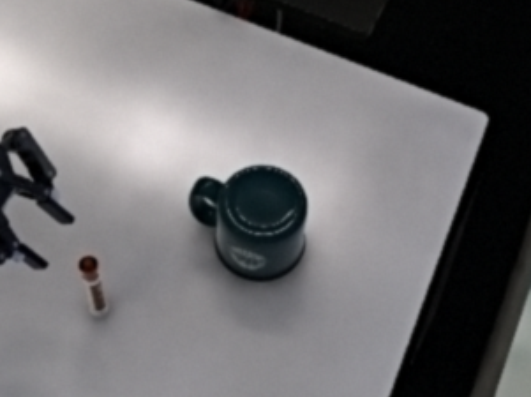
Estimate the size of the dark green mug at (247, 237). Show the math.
Actual span ≈ 12.8 cm
Edges: (247, 168), (247, 280)
Span in the image = 280 − 168 = 112 px
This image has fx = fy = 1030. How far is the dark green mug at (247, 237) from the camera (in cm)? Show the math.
Depth = focal length × actual span ÷ span in the image = 1030 × 12.8 ÷ 112 = 117.7 cm
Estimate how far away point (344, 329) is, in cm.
113.0
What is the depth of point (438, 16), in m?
2.463
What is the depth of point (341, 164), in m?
1.238
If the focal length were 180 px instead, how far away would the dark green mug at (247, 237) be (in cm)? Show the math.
Depth = focal length × actual span ÷ span in the image = 180 × 12.8 ÷ 112 = 20.6 cm
